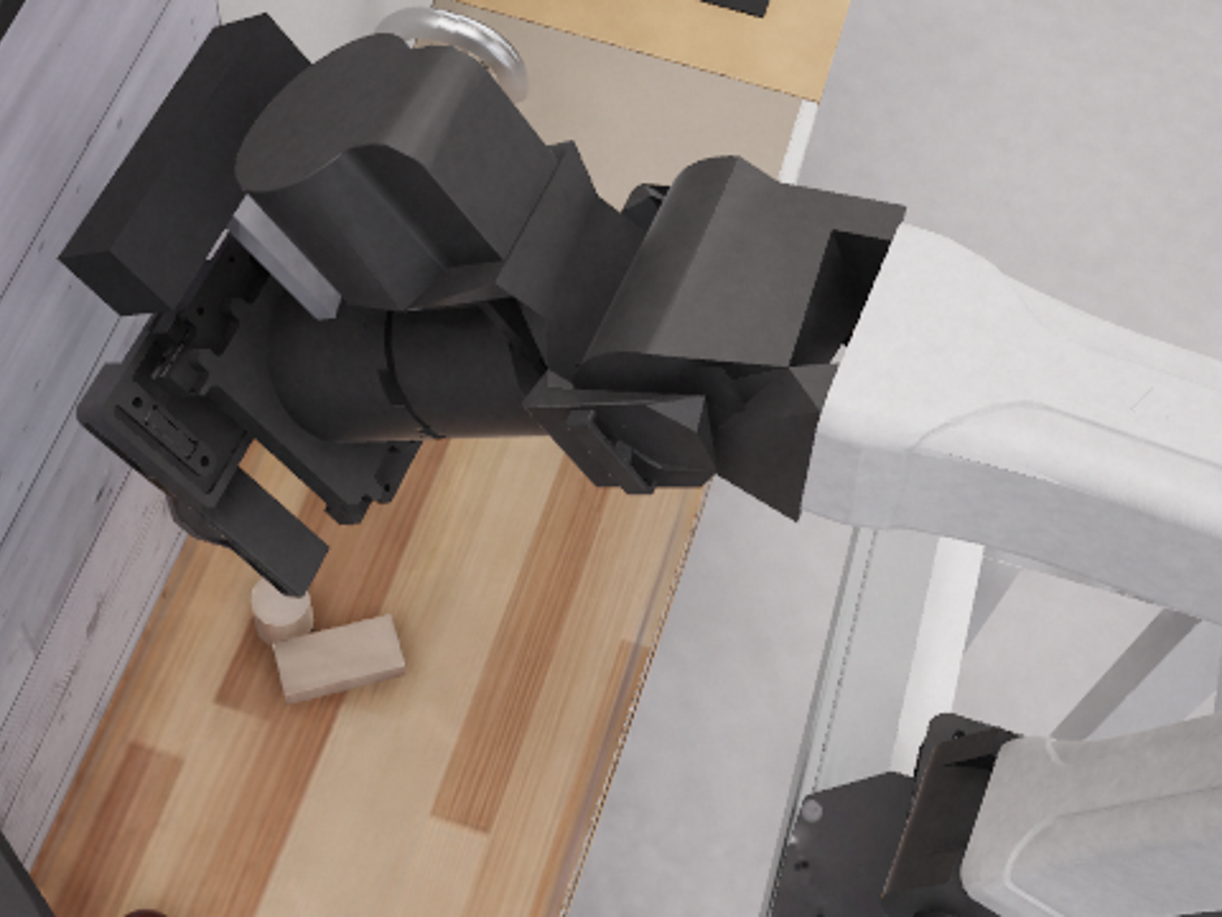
Question: Estimate the camera's range to the natural wood rectangular block. No need to be exact.
Answer: 86 cm

Question: How long is the natural wood rectangular block at its longest point? No need to be exact.
Answer: 6 cm

Question: Does the natural wood rectangular block stretch wider than 2 cm?
Answer: yes

